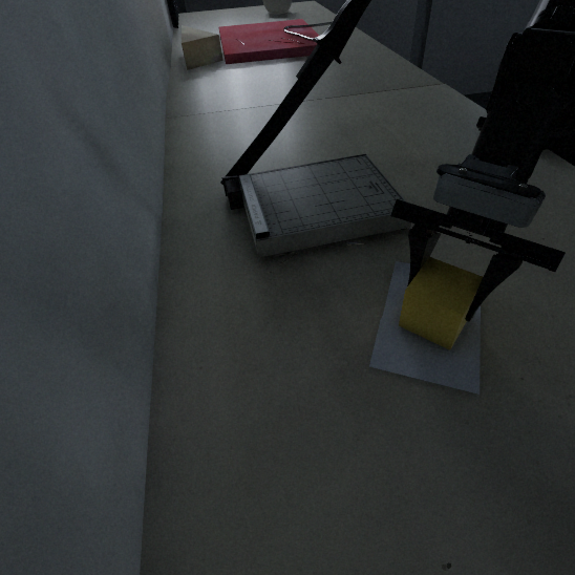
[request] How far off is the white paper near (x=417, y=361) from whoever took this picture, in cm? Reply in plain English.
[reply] It's roughly 38.9 cm from the lens.
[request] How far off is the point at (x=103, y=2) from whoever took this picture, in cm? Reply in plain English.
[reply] It's roughly 67.8 cm from the lens.
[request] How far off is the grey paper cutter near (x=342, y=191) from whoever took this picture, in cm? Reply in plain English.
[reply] It's roughly 57.2 cm from the lens.
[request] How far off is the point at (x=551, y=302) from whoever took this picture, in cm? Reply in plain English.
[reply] It's roughly 43.4 cm from the lens.
